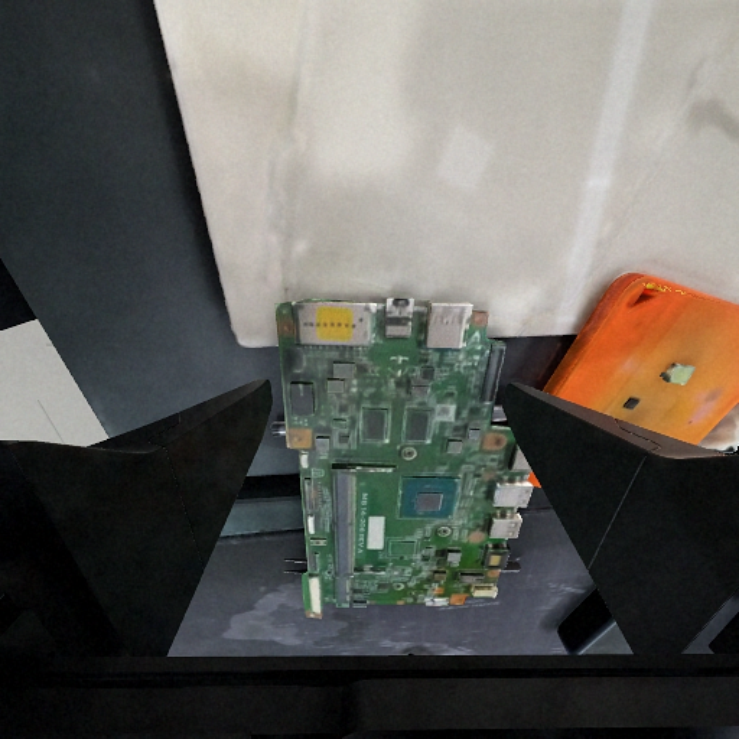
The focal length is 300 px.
the surface at (666, 234) camera range = 10.6 centimetres.
the green circuit board @ (436, 479) camera range = 13.9 centimetres.
the surface at (719, 393) camera range = 12.8 centimetres.
the surface at (354, 126) camera range = 8.7 centimetres.
the surface at (443, 331) camera range = 10.7 centimetres.
the surface at (300, 598) camera range = 19.5 centimetres.
the surface at (469, 41) distance to camera = 8.0 centimetres.
